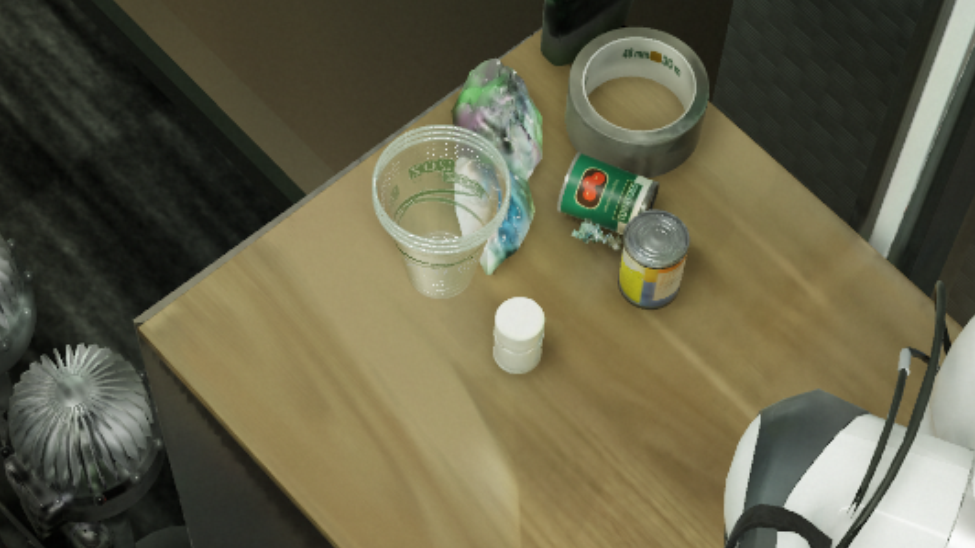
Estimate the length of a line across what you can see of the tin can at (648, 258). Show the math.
Actual size ≈ 4.6 cm
Edges: (621, 255), (685, 263)
Size in pixels = √((685 − 621)² + (263 − 255)²) = 64 px
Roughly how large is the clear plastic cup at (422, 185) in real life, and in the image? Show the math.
Actual size ≈ 9.5 cm
Edges: (372, 185), (510, 185)
Size in pixels = 510 − 372 = 138 px
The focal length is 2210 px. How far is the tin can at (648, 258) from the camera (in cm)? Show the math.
Depth = focal length × actual size / size in pixels = 2210 × 4.6 / 64 = 158.8 cm
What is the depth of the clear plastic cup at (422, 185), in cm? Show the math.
Depth = focal length × actual size / size in pixels = 2210 × 9.5 / 138 = 152.1 cm
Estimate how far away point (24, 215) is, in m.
2.865
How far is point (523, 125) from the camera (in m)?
1.629
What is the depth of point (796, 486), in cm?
108.7
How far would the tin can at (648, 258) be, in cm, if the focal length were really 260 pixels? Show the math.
Depth = focal length × actual size / size in pixels = 260 × 4.6 / 64 = 18.7 cm
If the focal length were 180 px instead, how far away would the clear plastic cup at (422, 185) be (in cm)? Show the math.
Depth = focal length × actual size / size in pixels = 180 × 9.5 / 138 = 12.4 cm
